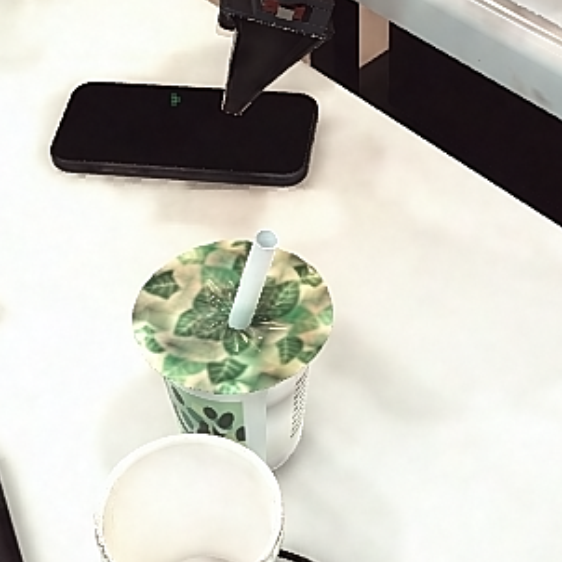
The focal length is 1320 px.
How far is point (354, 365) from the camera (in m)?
0.711
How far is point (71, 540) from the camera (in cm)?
64.2
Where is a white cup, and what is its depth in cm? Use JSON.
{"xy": [213, 512], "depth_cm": 59.3}
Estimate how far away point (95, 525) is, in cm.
53.6
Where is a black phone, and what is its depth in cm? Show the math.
Location: (129, 120)
Endpoints: (59, 124), (314, 141)
Size in pixels = √((314 − 59)² + (141 − 124)²) = 256 px
Physical size ≈ 16.5 cm
Distance = focal length × physical size ÷ size in pixels = 1320 × 16.5 ÷ 256 = 85.1 cm
